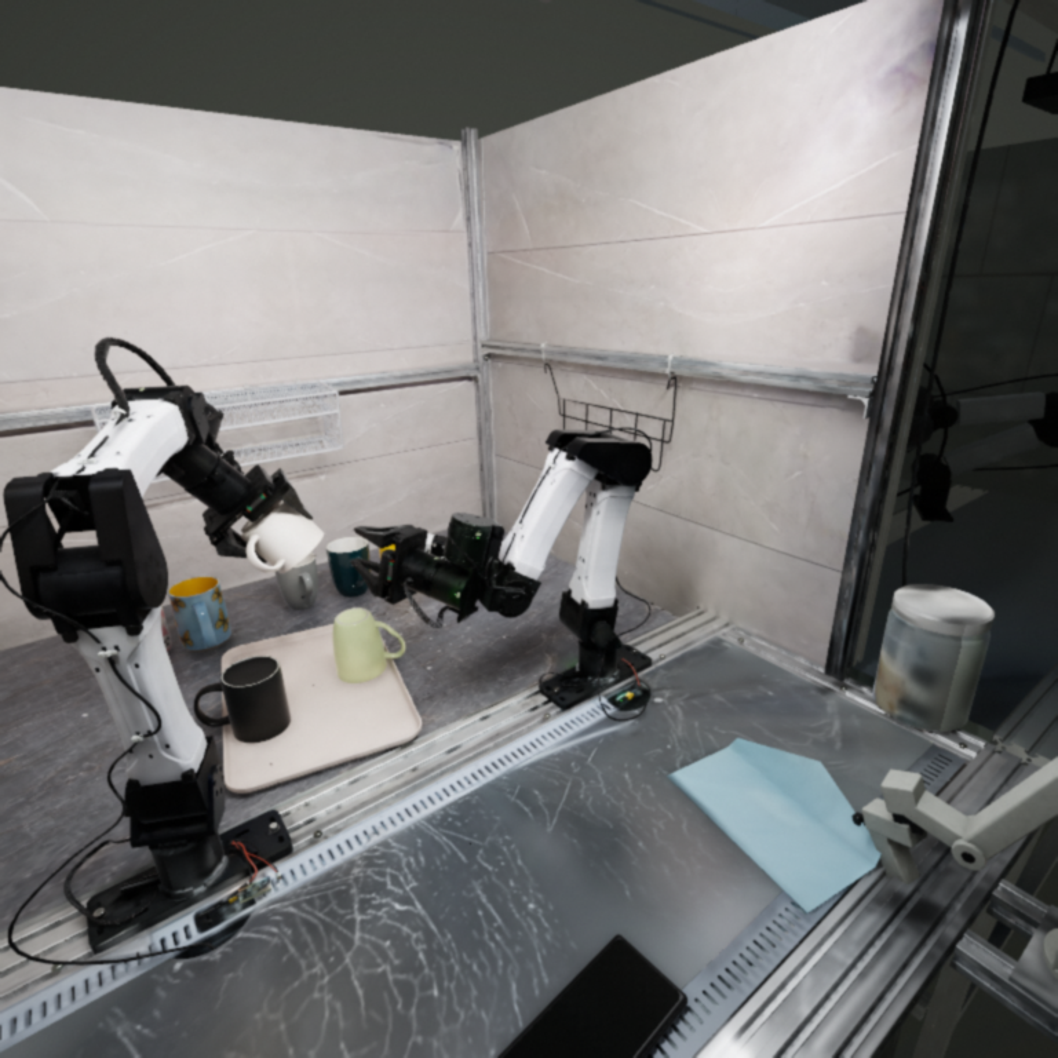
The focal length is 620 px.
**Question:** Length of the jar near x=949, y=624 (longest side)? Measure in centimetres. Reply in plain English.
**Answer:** 20.8 cm, roughly.

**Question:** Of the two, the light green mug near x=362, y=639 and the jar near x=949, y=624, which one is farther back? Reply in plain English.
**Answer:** That's the light green mug.

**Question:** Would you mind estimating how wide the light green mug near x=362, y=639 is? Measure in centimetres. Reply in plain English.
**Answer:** It measures about 11.9 cm.

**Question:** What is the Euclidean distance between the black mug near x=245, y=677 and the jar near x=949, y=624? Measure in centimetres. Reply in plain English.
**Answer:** 97.3 cm or so.

